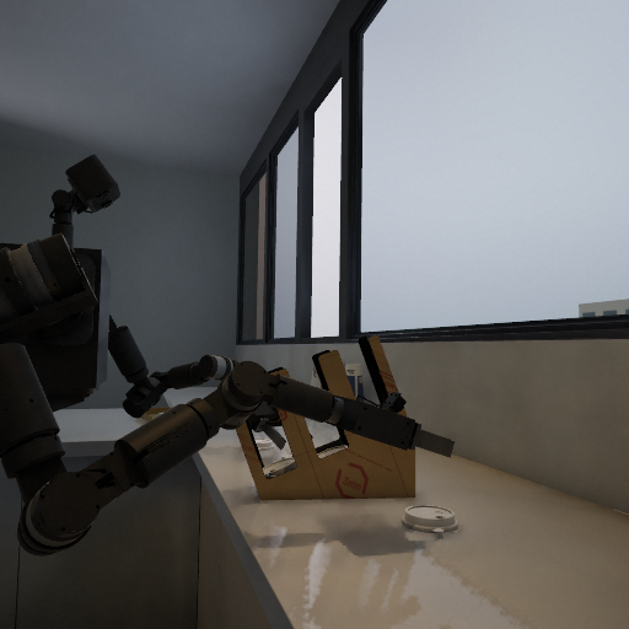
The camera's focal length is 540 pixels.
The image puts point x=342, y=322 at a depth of two thousand three hundred forty-eight millimetres.
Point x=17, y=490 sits one thousand five hundred forty-four millimetres from the camera.
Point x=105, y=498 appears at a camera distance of six hundred seven millimetres.
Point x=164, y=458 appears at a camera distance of six hundred forty-seven millimetres.
